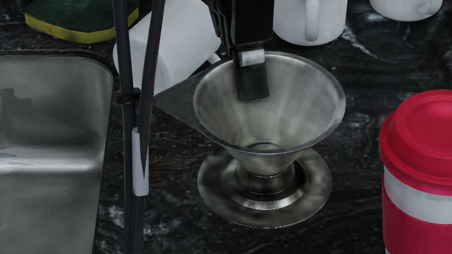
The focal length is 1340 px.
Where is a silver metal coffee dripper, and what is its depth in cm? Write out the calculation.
Location: (268, 131)
Endpoints: (227, 57), (310, 216)
Size in pixels = sqrt((310 - 227)^2 + (216 - 57)^2) = 179 px
Real size: about 12.9 cm
Distance from the camera = focal length * real size / size in pixels = 1340 * 12.9 / 179 = 96.6 cm
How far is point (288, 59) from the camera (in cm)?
96.1
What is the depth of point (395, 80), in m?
1.272
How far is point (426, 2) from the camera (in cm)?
132.9
